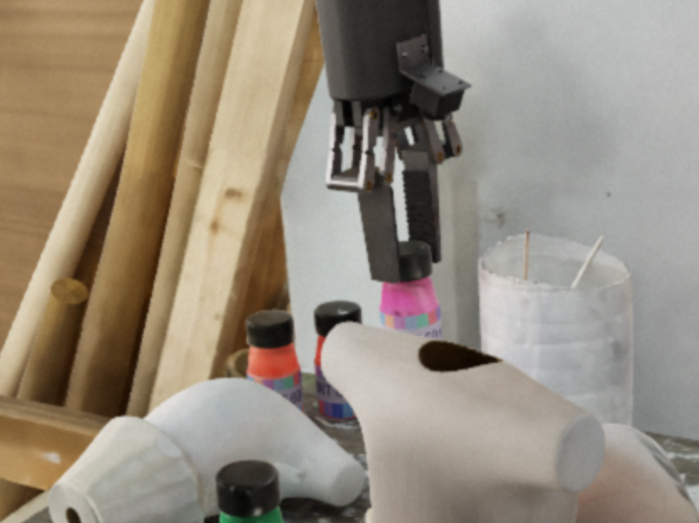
### Distance of the spot at pixel (645, 409) from the lens? Reply in plain English.
From the viewpoint of this photo, the spot at pixel (645, 409) is 1.2 metres away.

### Now find how far the spot at pixel (26, 299) is from the white molded form at (463, 490). Reply in plain English.
The spot at pixel (26, 299) lies at a distance from the white molded form at (463, 490) of about 1.2 metres.

### In three-dimensional space, how far apart are the spot at pixel (117, 172) and the spot at pixel (262, 183)? Reply in plain English.
The direct distance between the spot at pixel (117, 172) and the spot at pixel (262, 183) works out to 0.4 metres.

### Please tell me the depth of the spot at pixel (433, 19) as seen from the camera. Reply in plain English.
The z-distance from the camera to the spot at pixel (433, 19) is 0.8 metres.

### What is the distance between the camera and the white molded form at (463, 490)? Reply in plain English.
The image puts the white molded form at (463, 490) at a depth of 0.5 metres.

### Where along the depth axis is the spot at pixel (262, 183), counting from the camera? Reply in plain English.
The spot at pixel (262, 183) is at a depth of 1.1 metres.

